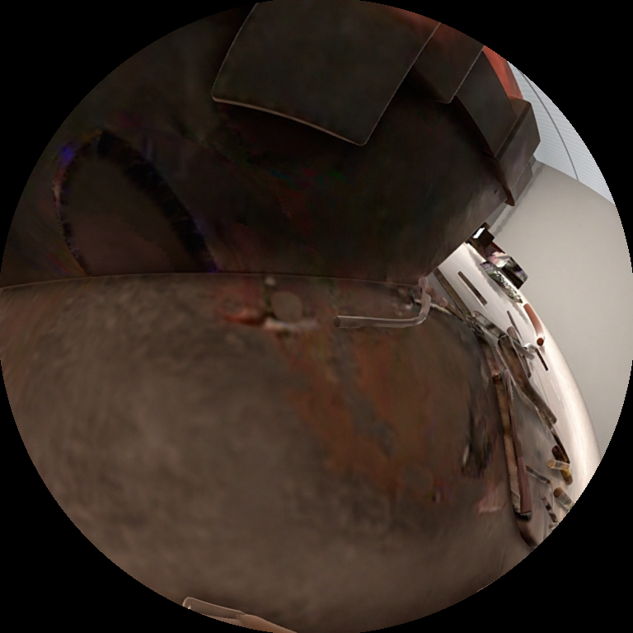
> The spot at pixel (96,433) further away than the spot at pixel (447,195)? Write 1 for yes and 0 for no.
0
> does the spot at pixel (502,402) sit closer to the lens than the spot at pixel (100,275) does
Write 1 for yes and 0 for no.
0
> What's the camera's distance to the spot at pixel (232,369), in metres? Just the number.
0.074
> What's the camera's distance to the spot at pixel (155,257), in metres? Just the number.
0.074
> The spot at pixel (140,328) — depth, in metres? Just the number.
0.066
